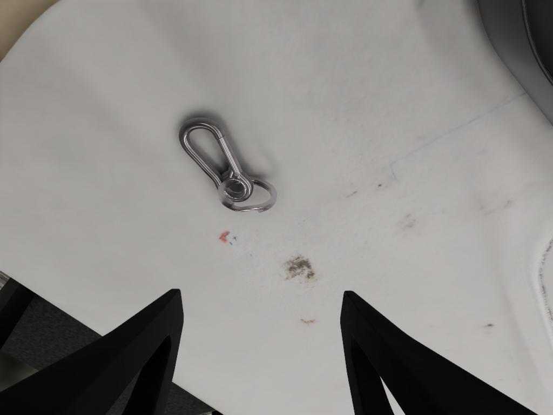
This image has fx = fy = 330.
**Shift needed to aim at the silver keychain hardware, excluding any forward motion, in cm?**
Left: 2.1 cm, then up: 1.7 cm.

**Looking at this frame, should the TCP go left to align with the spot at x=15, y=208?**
Yep.

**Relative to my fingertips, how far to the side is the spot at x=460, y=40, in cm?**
Right: 8.3 cm.

